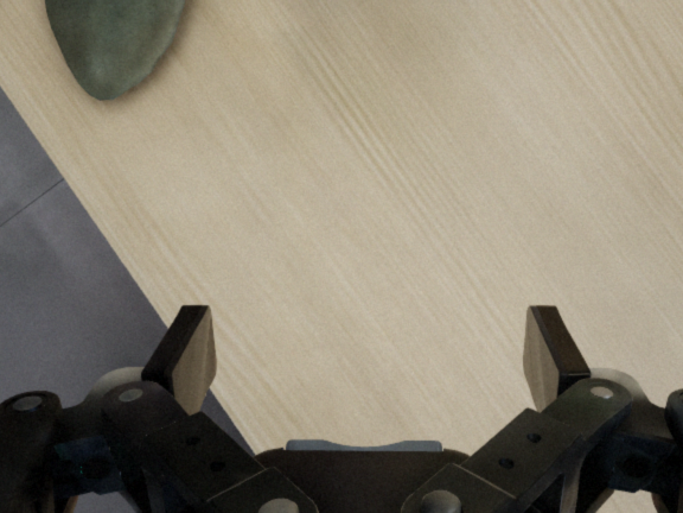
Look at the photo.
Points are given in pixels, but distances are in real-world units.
| distance between the spot at pixel (352,225) and the spot at pixel (455,94) | 3.5 inches. |
| nearer to lens (the spot at pixel (568,141) / the spot at pixel (568,501)) | The spot at pixel (568,501). |
| farther object (the spot at pixel (491,118) | the spot at pixel (2,460)) | The spot at pixel (491,118). |
| estimated depth of the spot at pixel (319,381) | 15.3 inches. |
| the spot at pixel (352,225) depth (from camera) | 15.4 inches. |
| camera range to the spot at pixel (455,94) | 15.5 inches. |
